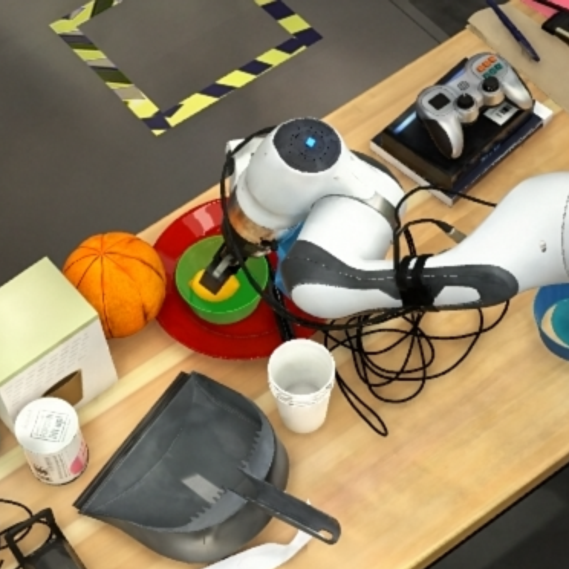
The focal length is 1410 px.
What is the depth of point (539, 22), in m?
2.04
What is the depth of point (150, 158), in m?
3.23
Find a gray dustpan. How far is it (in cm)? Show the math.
Pixel: (228, 473)
Opposite edges: (174, 559), (276, 434)
Size in the image = √((276 − 174)² + (559 − 434)²) = 161 px
Real size ≈ 18.9 cm
Depth = focal length × real size / size in the image = 1410 × 18.9 / 161 = 165.5 cm
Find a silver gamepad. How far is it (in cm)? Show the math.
Pixel: (473, 84)
Opposite edges: (428, 131), (515, 72)
Size in the image = √((515 − 428)² + (131 − 72)²) = 105 px
Real size ≈ 14.4 cm
Depth = focal length × real size / size in the image = 1410 × 14.4 / 105 = 193.4 cm
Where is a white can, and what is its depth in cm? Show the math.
Pixel: (52, 455)
Opposite edges: (34, 400), (71, 481)
Size in the image = √((71 − 34)² + (481 − 400)²) = 89 px
Real size ≈ 11.4 cm
Depth = focal length × real size / size in the image = 1410 × 11.4 / 89 = 180.6 cm
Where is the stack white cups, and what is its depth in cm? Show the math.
Pixel: (305, 377)
Opposite edges: (269, 386), (333, 386)
Size in the image = 333 − 269 = 64 px
Real size ≈ 7.5 cm
Depth = focal length × real size / size in the image = 1410 × 7.5 / 64 = 165.2 cm
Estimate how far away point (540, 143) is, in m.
1.93
